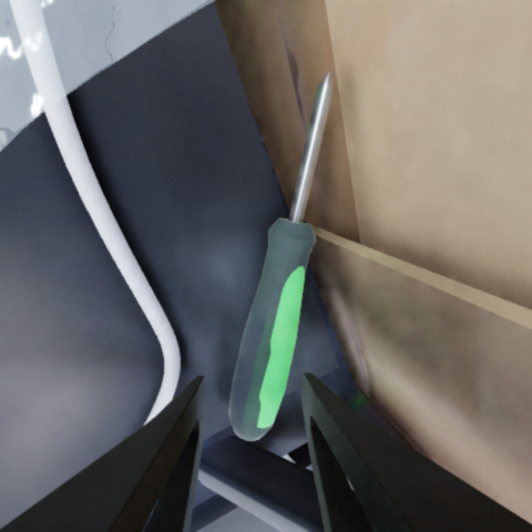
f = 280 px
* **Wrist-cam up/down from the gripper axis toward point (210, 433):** down
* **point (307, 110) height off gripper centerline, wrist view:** up 4 inches
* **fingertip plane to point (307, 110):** 2 inches
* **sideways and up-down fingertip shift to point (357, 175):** right 2 inches; up 3 inches
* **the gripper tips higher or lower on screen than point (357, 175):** lower
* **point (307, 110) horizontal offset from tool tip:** right 1 inch
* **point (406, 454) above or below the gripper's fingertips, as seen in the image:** below
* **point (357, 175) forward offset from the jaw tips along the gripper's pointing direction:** 1 inch
